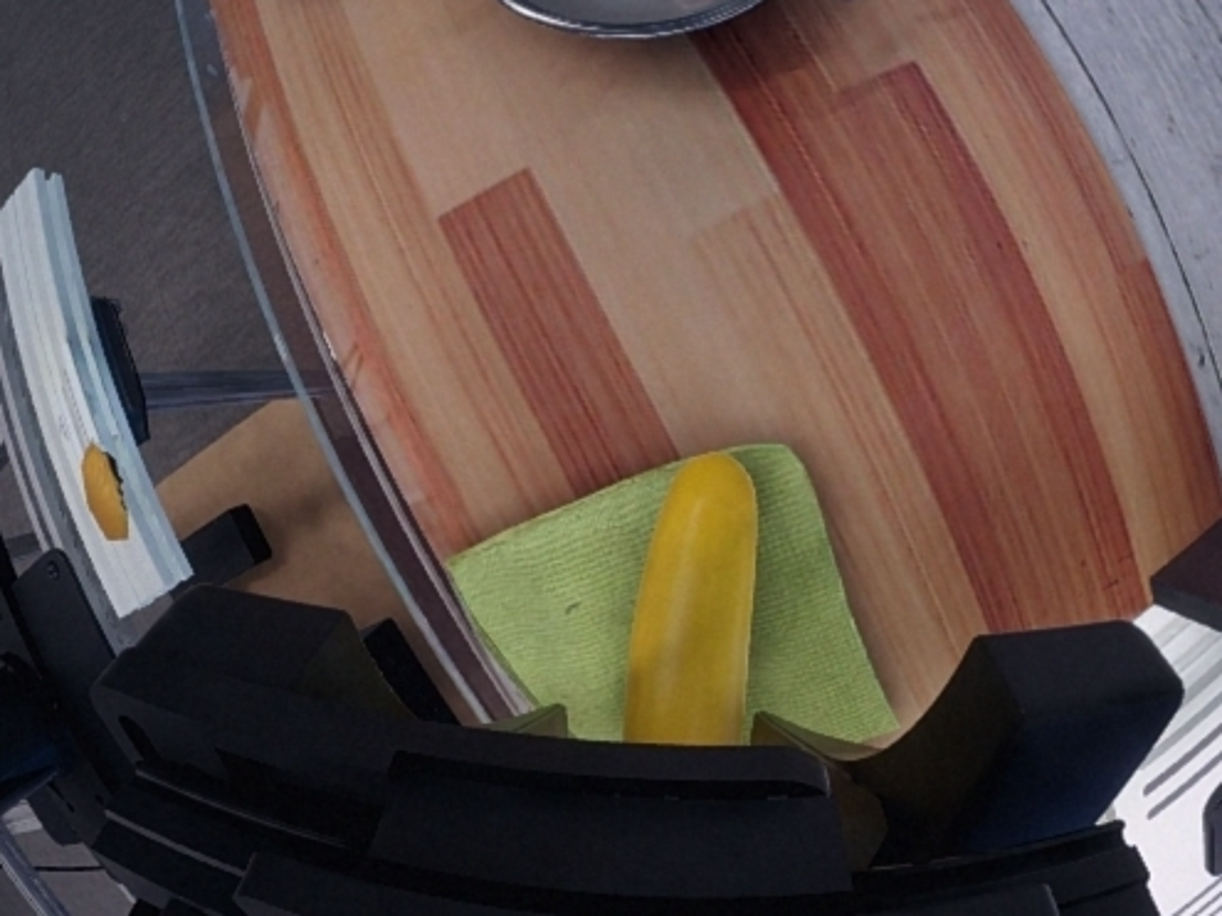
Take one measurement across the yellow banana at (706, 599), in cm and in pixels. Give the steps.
True size: about 2.7 cm
Edges: (637, 595), (752, 603)
Apparent size = sqrt((752 - 637)^2 + (603 - 595)^2) = 115 px
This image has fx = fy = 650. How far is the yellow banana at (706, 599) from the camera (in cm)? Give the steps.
Distance from the camera = focal length * true size / apparent size = 650 * 2.7 / 115 = 15.3 cm
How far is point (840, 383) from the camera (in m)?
0.17
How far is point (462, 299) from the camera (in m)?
0.17
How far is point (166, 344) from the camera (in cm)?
69.3
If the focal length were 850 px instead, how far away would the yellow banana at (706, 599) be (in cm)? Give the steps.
Distance from the camera = focal length * true size / apparent size = 850 * 2.7 / 115 = 20.0 cm
